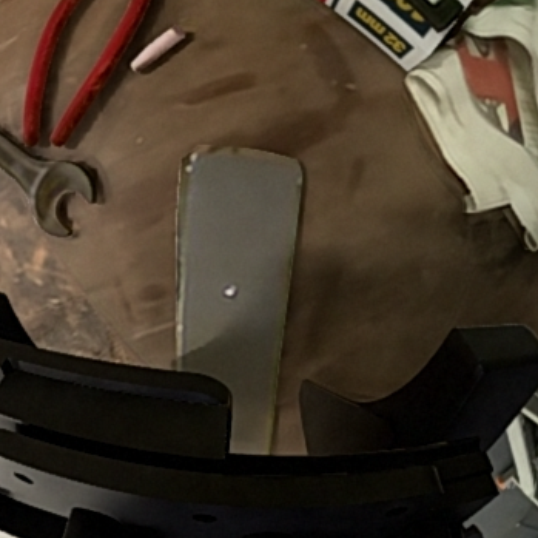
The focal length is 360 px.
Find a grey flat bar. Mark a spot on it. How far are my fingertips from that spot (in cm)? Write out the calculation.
Where the fingertips would meet: pixel (227, 383), depth ≈ 15.2 cm
Grey flat bar: pixel (227, 221), depth ≈ 15.5 cm
Forward = object depth - fingertip depth = 15.5 - 15.2 = 0.3 cm
Right of the fingertips ≈ 0.1 cm
Down from the fingertips ≈ -7.3 cm
Distance = √(forward² + right² + down²) = √(0.3² + 0.1² + (-7.3)²) = 7.3 cm
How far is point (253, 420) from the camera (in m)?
0.162
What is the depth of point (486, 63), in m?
0.141
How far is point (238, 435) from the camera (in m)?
0.163
